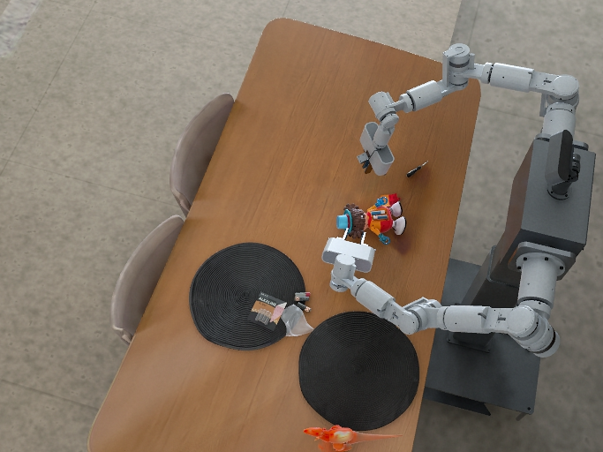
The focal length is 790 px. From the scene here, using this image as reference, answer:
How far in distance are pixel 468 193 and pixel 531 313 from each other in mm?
1805

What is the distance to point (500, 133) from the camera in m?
3.95

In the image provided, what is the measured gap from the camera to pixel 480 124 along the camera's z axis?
397.4 cm

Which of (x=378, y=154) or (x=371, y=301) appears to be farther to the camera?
(x=378, y=154)

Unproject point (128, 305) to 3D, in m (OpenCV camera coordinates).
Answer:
(-0.590, 0.273, 2.684)

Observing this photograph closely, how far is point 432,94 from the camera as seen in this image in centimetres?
250.4

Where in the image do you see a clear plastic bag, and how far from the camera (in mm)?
[290, 313], 2612 mm

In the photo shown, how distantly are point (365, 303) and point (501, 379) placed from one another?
102.7 centimetres

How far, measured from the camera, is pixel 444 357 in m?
3.10

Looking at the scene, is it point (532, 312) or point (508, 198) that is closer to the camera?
point (532, 312)

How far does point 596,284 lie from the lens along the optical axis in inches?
140.93

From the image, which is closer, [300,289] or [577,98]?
[577,98]

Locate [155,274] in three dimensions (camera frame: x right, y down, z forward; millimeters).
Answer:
(-524, 173, 2828)

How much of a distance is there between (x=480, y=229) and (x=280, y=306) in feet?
4.68

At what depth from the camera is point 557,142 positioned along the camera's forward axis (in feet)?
6.76

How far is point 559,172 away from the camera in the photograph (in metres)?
2.01

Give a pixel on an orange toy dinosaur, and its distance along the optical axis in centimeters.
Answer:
(339,435), 232.4 centimeters

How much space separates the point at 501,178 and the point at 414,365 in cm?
157.2

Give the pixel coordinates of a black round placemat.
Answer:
[371, 387]

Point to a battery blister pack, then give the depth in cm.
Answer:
(268, 311), 261.7 cm

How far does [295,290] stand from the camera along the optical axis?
2665 mm
